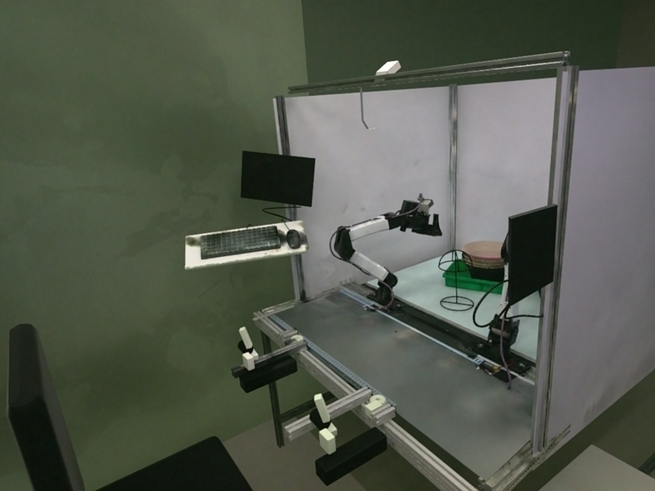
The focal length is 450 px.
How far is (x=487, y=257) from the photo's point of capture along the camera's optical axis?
202.7cm

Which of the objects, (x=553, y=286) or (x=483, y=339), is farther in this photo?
(x=483, y=339)

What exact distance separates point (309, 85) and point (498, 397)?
1.282 metres

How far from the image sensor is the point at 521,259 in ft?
2.985

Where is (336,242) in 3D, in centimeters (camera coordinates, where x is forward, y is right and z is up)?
(194.4, 4.0, 1.2)

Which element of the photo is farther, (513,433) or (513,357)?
(513,357)

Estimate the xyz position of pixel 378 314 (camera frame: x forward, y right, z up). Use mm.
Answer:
(1969, 225, -301)

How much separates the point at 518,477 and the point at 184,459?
109.7cm

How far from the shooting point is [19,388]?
0.941 meters

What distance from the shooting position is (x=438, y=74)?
1212 millimetres

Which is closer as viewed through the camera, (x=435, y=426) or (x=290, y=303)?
(x=435, y=426)

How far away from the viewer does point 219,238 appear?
1.891 m

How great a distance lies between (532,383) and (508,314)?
226mm

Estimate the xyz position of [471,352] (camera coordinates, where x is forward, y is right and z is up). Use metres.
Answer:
(1.627, 0.521, -0.387)

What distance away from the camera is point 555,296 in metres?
1.050

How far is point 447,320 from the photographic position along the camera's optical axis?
1881 mm

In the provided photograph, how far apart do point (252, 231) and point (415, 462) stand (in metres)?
1.107

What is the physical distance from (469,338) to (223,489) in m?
1.012

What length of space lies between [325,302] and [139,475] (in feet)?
3.305

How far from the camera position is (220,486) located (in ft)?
4.794

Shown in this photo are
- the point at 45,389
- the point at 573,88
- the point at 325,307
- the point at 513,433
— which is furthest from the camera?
the point at 325,307

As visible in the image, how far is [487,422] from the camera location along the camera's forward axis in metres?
1.289

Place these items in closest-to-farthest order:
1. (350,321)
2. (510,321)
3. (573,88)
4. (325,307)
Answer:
(573,88) < (510,321) < (350,321) < (325,307)
